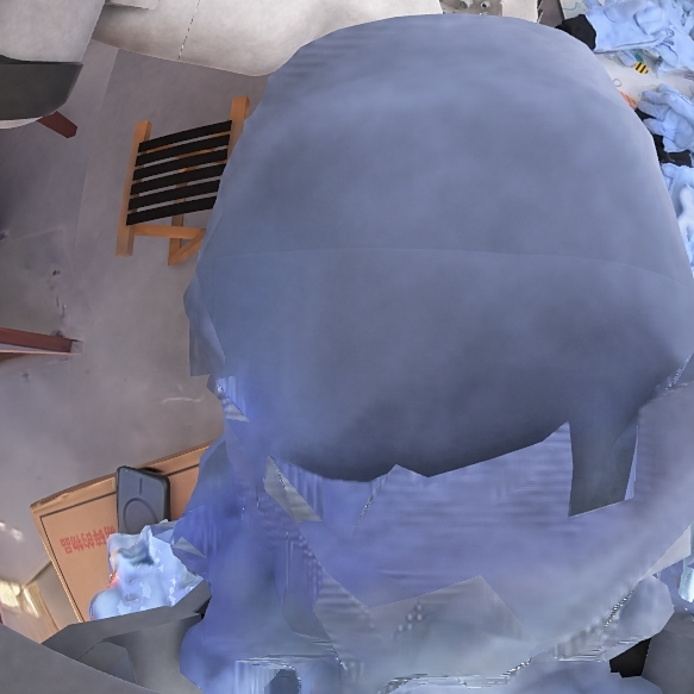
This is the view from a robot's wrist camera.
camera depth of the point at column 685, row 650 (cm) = 4.5
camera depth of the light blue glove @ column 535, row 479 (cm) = 2.8
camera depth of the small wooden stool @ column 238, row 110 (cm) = 77.1
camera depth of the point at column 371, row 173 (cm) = 5.3
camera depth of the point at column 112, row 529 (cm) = 46.4
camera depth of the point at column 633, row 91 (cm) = 84.4
